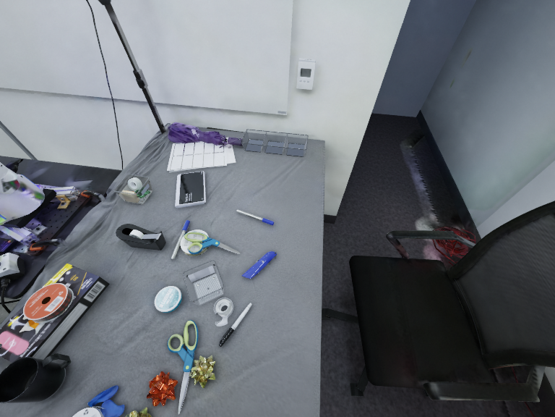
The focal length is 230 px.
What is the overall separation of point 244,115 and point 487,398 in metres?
1.417

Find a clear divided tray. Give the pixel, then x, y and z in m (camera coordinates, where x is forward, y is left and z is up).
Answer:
(295, 149), at (1.141, -0.090, 0.289)

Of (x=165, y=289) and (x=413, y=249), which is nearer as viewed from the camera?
(x=165, y=289)

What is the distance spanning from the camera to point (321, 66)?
1007 mm

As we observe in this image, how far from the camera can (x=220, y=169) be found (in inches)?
43.92

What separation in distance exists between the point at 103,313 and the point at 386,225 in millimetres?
1775

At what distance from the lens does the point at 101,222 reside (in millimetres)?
905

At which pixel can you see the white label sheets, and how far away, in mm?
[188, 152], 1185 mm

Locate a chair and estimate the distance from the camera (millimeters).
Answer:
(496, 333), 863 millimeters

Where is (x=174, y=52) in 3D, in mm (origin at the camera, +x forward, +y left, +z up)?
(1038, 459, 694)

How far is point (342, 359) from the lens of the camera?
124.4 cm

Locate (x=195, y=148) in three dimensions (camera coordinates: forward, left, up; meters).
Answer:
(1.209, 0.426, 0.313)

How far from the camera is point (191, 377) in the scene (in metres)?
0.580

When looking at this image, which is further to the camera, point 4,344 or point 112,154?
point 112,154

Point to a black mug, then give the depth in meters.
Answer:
[19, 378], 0.553 meters

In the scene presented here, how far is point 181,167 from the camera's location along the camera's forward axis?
3.643 ft

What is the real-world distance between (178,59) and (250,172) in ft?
1.975

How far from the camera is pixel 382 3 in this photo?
0.827 m

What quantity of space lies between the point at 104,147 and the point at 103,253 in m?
1.109

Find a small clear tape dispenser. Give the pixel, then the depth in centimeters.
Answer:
(220,302), 70.2 centimeters

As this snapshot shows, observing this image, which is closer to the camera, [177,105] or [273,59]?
[273,59]

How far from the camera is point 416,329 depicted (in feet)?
3.031
